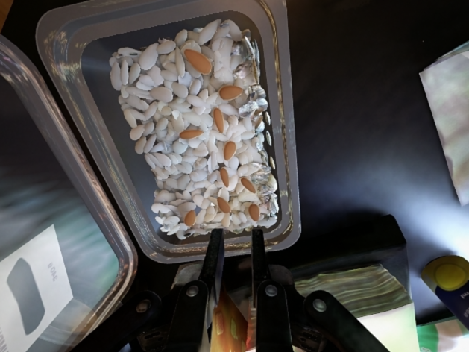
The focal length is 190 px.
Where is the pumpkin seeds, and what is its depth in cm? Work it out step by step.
Location: (148, 92)
Edges: (135, 145), (262, 119)
Size in pixels = sqrt((262 - 135)**2 + (145 - 119)**2) = 130 px
Real size ~ 10.1 cm
Distance from the camera = focal length * real size / size in pixels = 190 * 10.1 / 130 = 14.8 cm
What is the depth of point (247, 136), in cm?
14.0
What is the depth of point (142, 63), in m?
0.13
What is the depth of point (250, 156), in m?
0.15
